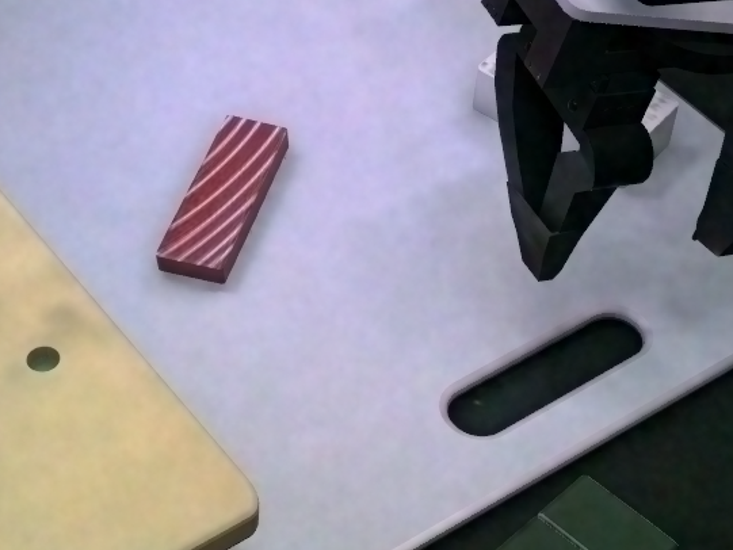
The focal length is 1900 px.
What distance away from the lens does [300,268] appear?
26.52 inches

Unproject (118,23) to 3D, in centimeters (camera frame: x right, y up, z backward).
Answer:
(-10.0, 10.1, -76.1)

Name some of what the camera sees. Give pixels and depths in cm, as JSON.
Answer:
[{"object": "striped reddish block", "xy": [210, 220], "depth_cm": 67.2}]

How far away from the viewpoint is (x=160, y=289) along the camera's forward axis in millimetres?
662

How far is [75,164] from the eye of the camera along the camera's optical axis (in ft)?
2.306

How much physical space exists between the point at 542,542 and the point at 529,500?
58 millimetres

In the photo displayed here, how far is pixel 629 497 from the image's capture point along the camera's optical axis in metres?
0.622

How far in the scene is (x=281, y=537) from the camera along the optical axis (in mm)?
593

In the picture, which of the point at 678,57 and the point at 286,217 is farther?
the point at 286,217

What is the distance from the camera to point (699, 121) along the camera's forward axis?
2.439 ft

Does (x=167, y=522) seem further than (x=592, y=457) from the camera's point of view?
No

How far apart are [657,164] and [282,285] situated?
0.519ft

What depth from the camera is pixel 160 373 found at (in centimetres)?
63.6

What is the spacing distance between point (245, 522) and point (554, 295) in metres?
0.230

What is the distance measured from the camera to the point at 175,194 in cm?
69.5

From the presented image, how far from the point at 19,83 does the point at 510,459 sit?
252 millimetres

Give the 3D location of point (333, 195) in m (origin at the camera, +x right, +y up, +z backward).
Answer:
(-0.012, 0.029, -0.701)
